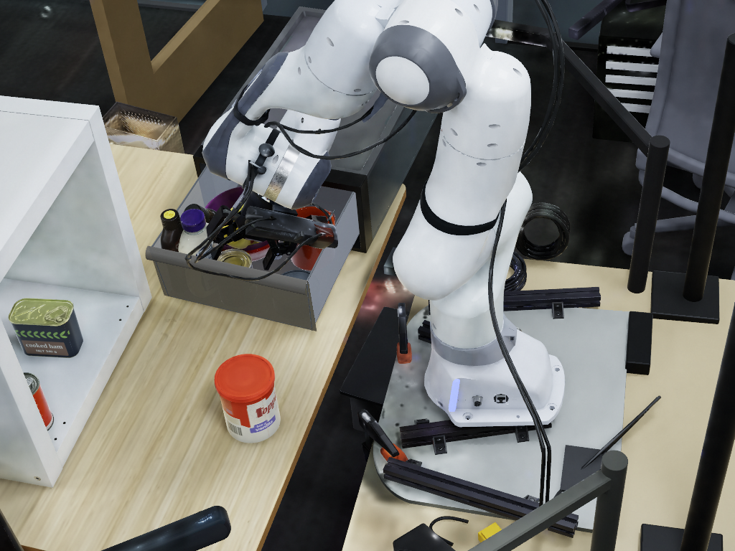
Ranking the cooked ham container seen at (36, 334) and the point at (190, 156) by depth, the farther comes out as the point at (190, 156).
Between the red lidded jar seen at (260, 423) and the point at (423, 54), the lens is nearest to the point at (423, 54).
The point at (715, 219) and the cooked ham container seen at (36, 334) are 1.1 m apart.
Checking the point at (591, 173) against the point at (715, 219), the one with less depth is the point at (715, 219).
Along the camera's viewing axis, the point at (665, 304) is 2.0 m out.
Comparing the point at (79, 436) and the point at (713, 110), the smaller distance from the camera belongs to the point at (79, 436).
